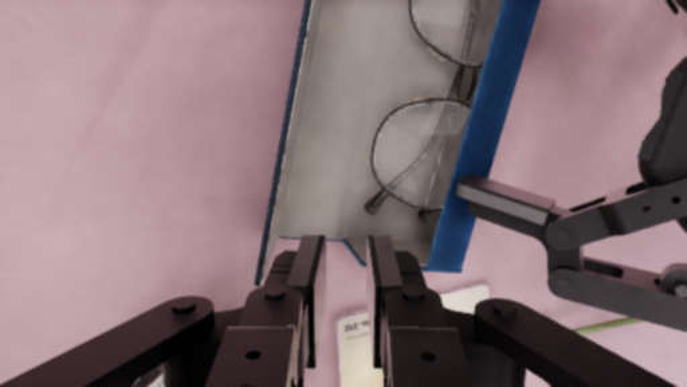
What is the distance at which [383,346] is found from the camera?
0.12 meters

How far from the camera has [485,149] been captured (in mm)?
233

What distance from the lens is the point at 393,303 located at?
112 mm

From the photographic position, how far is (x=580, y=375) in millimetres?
88

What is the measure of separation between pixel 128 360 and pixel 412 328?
0.05 meters

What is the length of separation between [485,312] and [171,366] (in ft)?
0.21

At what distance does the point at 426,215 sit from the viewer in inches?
9.91

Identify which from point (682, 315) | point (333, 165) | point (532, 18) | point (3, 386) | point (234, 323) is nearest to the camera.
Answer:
point (3, 386)

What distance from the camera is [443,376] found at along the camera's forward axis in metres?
0.08

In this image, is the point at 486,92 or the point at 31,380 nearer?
the point at 31,380

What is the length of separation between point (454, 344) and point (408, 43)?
0.17m

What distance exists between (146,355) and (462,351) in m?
0.06

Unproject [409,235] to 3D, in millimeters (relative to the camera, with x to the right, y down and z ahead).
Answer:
(35, 22, 273)

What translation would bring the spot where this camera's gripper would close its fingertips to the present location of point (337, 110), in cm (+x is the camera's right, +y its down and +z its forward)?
(-0.4, -6.1, 8.1)

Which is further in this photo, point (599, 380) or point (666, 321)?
point (666, 321)

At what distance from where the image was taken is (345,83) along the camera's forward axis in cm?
23.2

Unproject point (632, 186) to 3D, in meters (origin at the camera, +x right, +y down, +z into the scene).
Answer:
(0.113, -0.003, 0.206)

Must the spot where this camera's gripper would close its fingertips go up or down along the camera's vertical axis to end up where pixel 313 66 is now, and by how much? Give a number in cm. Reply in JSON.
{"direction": "up", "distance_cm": 7.8}

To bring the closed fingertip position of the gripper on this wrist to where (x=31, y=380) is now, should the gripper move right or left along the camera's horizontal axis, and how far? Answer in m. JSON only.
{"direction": "left", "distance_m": 0.052}

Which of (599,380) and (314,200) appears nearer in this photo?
(599,380)

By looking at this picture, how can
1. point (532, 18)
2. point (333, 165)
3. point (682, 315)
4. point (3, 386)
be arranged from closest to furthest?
point (3, 386) < point (682, 315) < point (532, 18) < point (333, 165)

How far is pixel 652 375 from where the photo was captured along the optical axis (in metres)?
0.09

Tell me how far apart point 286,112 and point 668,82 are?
0.13 metres

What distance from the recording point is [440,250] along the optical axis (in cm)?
24.4

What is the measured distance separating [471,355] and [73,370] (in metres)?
0.07

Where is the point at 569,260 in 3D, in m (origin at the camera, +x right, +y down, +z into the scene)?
(0.088, 0.026, 0.204)

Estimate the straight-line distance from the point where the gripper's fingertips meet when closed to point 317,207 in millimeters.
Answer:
97
